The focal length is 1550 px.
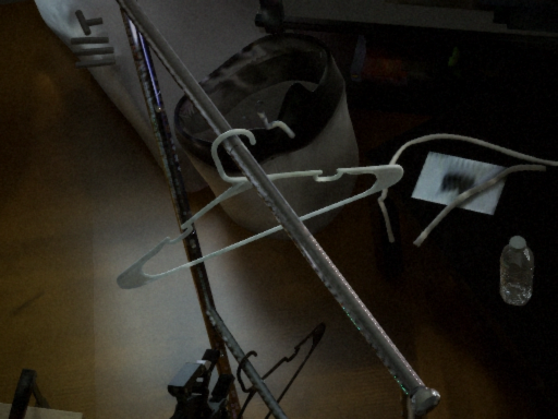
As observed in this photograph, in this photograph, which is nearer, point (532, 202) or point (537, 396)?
point (532, 202)

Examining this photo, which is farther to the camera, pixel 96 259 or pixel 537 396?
pixel 96 259

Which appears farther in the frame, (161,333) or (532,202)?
(161,333)

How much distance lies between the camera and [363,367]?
3595 mm

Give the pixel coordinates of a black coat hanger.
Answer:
(314,333)

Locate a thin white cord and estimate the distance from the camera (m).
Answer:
[478,142], 3.359 m

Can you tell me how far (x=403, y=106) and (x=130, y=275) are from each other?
201.4cm

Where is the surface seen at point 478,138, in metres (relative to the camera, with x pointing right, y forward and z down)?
(0.435, 3.381, -0.155)

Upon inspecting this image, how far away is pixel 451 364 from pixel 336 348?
0.272 m

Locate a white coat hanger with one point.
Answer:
(130, 280)

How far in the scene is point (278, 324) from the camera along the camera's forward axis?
12.088 feet

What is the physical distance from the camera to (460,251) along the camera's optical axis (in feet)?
10.563

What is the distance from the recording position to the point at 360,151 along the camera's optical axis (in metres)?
3.956

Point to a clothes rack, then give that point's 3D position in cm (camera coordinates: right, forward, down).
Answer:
(405,378), at (13.9, 170.6, 18.5)

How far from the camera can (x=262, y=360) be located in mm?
3634

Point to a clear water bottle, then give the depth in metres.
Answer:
(514, 262), 3.001 metres

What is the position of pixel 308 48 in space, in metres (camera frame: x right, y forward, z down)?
(0.071, 3.657, -0.378)

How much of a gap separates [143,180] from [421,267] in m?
0.763

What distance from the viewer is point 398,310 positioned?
144.49 inches

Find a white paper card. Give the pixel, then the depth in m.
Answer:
(460, 172), 3.330 m

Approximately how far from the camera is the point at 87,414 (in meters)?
3.605

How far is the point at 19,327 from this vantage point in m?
3.764

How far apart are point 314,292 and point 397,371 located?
6.594ft
